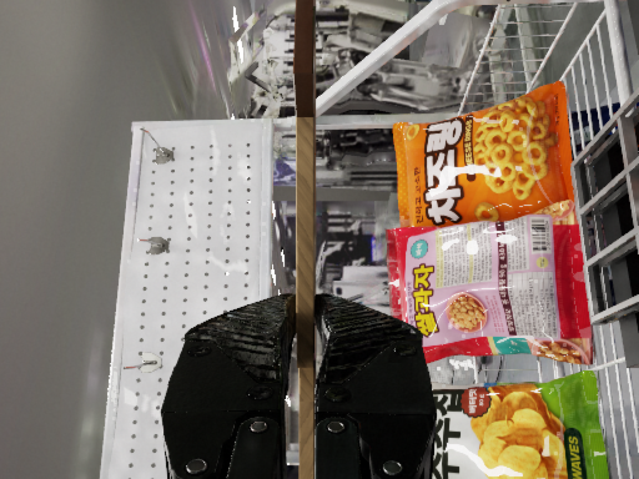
Prompt: If I'm looking through this camera, how far away is the point at 272,402?
Response: I'd say 12.8 centimetres.

Prompt: If I'm looking through this camera, how far away is the point at 333,402?
Response: I'd say 12.8 centimetres.

Prompt: If I'm looking through this camera, how far away is the point at 312,428?
Response: I'd say 20.3 centimetres.

Prompt: If I'm looking through this camera, how far away is the point at 408,455?
Response: I'd say 11.3 centimetres.

Prompt: If I'm looking through this camera, how far away is the point at 345,462?
Response: I'd say 11.2 centimetres.

Prompt: If I'm looking through this camera, how far away is the point at 169,267?
Response: I'd say 79.3 centimetres.

